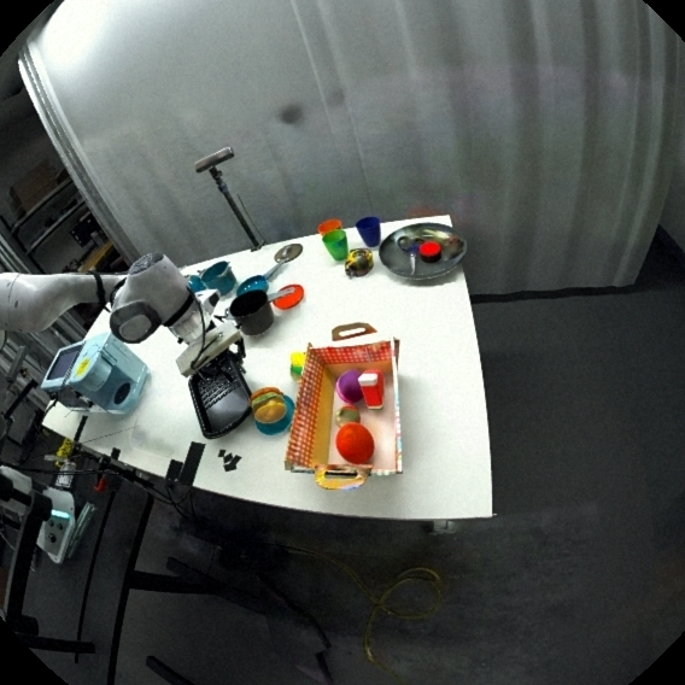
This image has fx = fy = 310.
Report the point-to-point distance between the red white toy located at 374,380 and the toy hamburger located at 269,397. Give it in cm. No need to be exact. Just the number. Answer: 23
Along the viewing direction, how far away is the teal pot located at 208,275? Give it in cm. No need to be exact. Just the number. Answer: 103
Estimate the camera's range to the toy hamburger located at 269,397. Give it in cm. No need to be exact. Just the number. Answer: 60
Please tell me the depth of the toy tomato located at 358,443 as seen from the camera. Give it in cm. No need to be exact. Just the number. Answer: 47
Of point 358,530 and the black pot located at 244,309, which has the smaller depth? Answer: black pot located at 244,309
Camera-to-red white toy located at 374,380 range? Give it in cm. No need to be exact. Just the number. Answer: 49
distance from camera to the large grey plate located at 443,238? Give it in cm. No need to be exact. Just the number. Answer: 86
